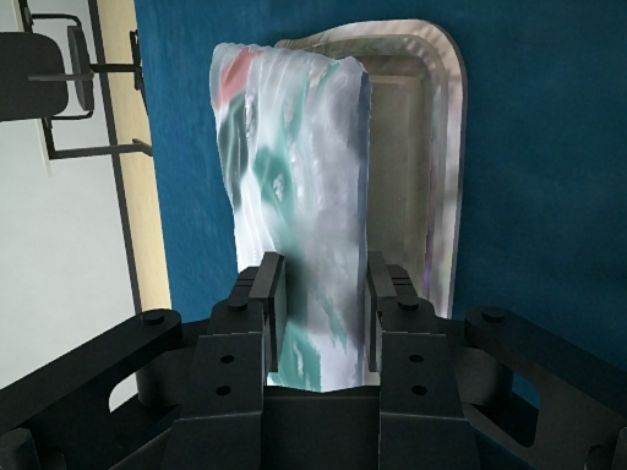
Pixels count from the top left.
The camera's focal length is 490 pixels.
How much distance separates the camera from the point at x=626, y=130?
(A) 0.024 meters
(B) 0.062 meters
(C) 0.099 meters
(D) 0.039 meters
(C)

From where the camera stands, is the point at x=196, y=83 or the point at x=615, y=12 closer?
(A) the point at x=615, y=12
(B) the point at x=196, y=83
(A)

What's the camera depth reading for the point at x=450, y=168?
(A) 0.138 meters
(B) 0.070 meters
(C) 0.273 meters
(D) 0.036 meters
(A)

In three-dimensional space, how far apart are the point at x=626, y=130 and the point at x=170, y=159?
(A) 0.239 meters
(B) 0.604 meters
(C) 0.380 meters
(C)

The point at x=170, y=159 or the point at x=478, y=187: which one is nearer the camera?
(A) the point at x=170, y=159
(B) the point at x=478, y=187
(B)

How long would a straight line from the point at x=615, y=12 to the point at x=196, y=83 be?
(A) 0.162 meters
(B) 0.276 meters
(B)

